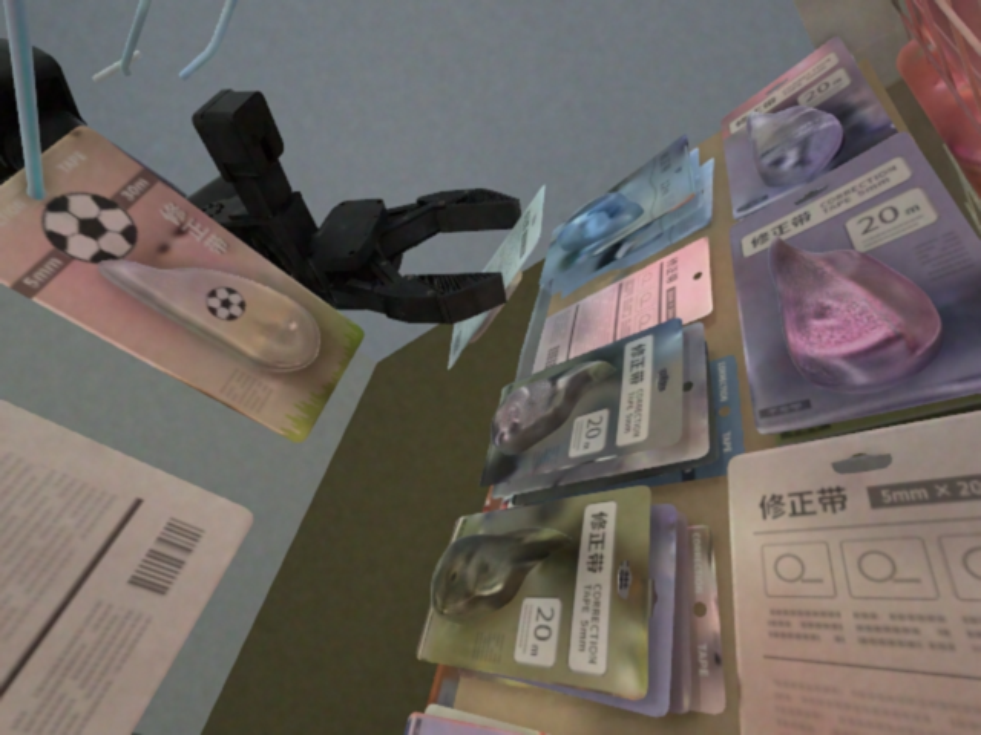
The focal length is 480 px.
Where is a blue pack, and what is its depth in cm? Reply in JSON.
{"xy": [564, 250], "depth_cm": 47.4}
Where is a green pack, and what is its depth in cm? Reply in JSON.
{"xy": [537, 561], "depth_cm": 24.8}
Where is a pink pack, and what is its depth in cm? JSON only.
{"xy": [129, 224], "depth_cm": 22.4}
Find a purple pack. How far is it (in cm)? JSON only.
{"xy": [849, 290], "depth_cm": 18.8}
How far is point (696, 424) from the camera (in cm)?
24.5
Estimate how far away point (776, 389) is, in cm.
20.3
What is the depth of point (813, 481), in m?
0.162
